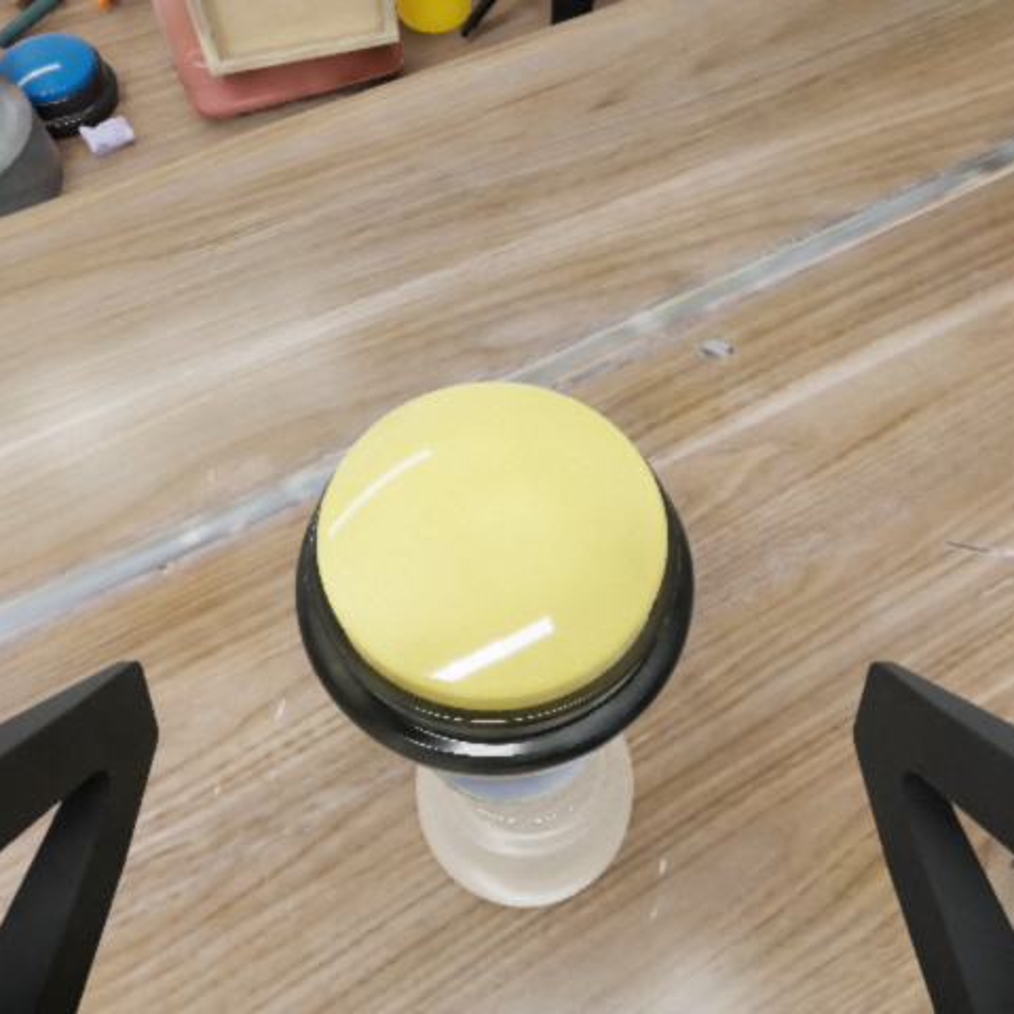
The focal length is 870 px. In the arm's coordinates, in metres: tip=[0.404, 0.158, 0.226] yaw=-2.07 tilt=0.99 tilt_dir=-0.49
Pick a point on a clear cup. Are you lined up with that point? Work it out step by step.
Clear cup: pixel (493, 843)
Spot straight below the gripper: (512, 851)
Error right in the image ≈ -0.007 m
Error up in the image ≈ 0.002 m
Image right, in the arm's axes = (cos(yaw), sin(yaw)) = (cos(-2.07), sin(-2.07)) = (-0.479, -0.878)
Image up, in the arm's axes = (-sin(yaw), cos(yaw)) = (0.878, -0.479)
Move = error right · image right + error up · image up = -0.007 · (-0.479, -0.878) + 0.002 · (0.878, -0.479) = (0.005, 0.005) m
New position = tip + move = (0.404, 0.158) + (0.005, 0.005) = (0.409, 0.163) m
Length of the move = √(0.005² + 0.005²) = 0.007 m
Lined up (within 0.02 m)? 0.007 < 0.02, so yes
